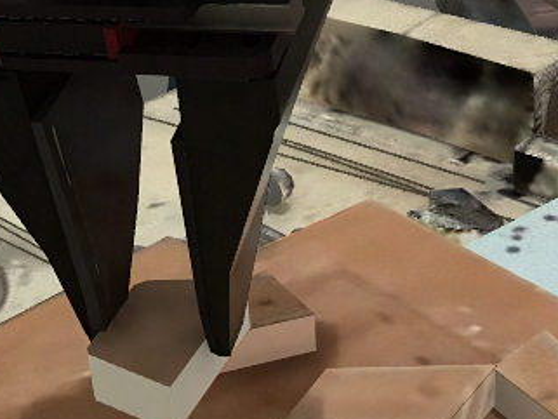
**Question:** Tell me how far into the scene point 166,393 sits, measured from the camera.
A) 22.0 inches
B) 14.1 inches
C) 9.0 inches
**Answer:** B)

**Question:** What's the as-the-crow-flies distance from point 166,393 to point 84,273?
A) 1.3 inches
B) 0.8 inches
C) 2.1 inches
**Answer:** A)

**Question:** Give the depth of point 183,199 relative to the camera.
A) 19.2 inches
B) 13.5 inches
C) 6.8 inches
D) 9.6 inches
**Answer:** B)

